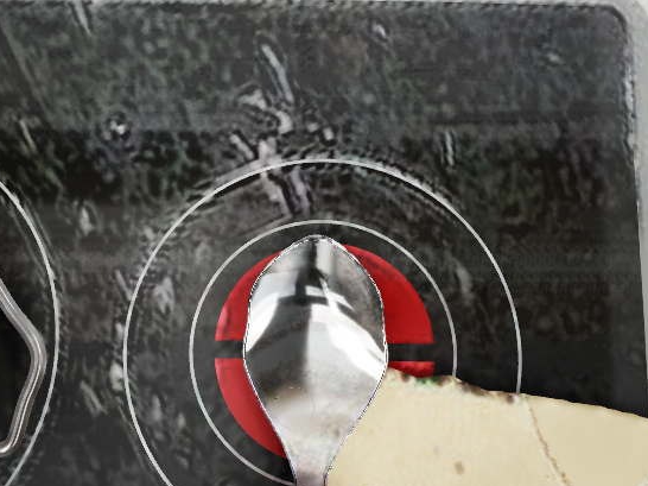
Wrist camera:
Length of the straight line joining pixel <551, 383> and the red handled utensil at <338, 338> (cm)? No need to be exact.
Roughly 5 centimetres

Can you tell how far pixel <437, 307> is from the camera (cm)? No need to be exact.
Roughly 17 centimetres

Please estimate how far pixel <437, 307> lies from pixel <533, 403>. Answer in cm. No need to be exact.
Roughly 3 centimetres

